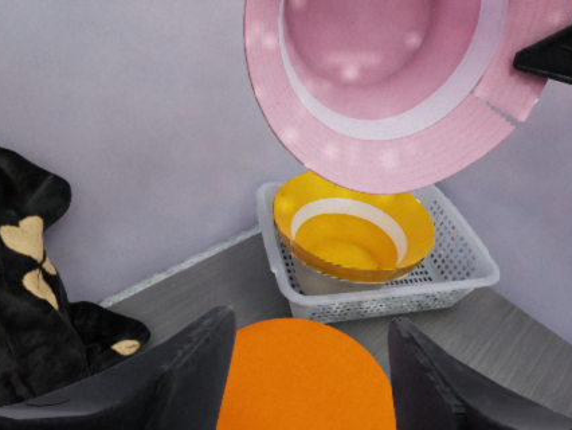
From the wrist camera view, is the spot at pixel 345,401 on the gripper's left side? No.
You're trying to reach the spot at pixel 398,7. Move left or right? right
Is the spot at pixel 324,405 within a radius of 400 mm around the gripper fingertips? Yes.
Tell me how much farther the gripper must advance to line up with the spot at pixel 398,7. Use millimeters. Just the number. 337
What distance separates the spot at pixel 345,401 from the camera (millimeters)? Just the number. 287
